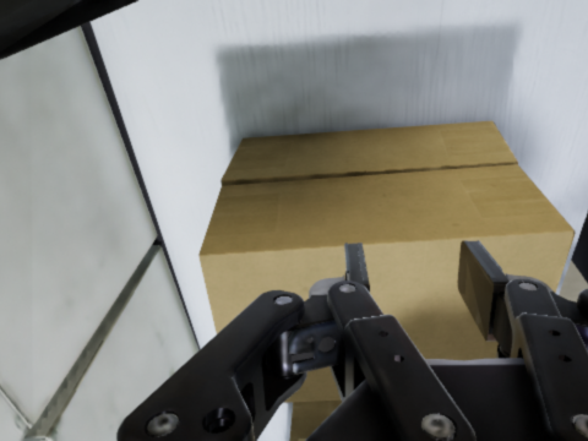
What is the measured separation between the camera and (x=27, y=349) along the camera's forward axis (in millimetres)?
287

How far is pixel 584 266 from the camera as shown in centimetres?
74.7

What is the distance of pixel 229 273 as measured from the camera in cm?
26.6

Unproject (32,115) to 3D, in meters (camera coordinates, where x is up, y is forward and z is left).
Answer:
(0.068, 0.295, 0.169)

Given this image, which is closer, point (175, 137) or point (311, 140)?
point (311, 140)

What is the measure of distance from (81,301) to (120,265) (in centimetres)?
5.5

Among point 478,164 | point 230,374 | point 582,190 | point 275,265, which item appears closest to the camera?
point 230,374

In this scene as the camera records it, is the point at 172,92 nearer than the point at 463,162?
No

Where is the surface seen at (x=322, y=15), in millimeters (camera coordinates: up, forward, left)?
(156, 325, -22)

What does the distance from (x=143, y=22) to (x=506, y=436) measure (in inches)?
14.25

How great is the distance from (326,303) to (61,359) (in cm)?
26.5

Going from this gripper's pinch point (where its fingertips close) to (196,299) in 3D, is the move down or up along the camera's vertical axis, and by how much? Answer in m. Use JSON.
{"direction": "down", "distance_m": 0.073}

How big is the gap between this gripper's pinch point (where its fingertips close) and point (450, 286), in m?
0.106

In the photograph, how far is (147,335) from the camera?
42.5cm

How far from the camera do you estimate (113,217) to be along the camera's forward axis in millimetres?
379

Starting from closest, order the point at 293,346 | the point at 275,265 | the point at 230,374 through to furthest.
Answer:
1. the point at 230,374
2. the point at 293,346
3. the point at 275,265

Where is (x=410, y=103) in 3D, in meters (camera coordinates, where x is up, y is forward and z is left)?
(0.100, 0.356, -0.100)

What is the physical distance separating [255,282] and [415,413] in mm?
201

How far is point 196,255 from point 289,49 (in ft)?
0.772

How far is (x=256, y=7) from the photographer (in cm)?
32.7

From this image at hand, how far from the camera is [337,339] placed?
120mm

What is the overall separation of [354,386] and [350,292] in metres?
0.028

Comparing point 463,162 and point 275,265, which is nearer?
point 275,265

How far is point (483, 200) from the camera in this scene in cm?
26.7

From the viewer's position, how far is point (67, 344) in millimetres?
323

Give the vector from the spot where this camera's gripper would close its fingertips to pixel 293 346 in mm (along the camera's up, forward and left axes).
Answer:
(-17, -51, 47)

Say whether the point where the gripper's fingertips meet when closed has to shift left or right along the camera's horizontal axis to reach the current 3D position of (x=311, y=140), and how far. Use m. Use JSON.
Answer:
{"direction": "left", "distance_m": 0.031}
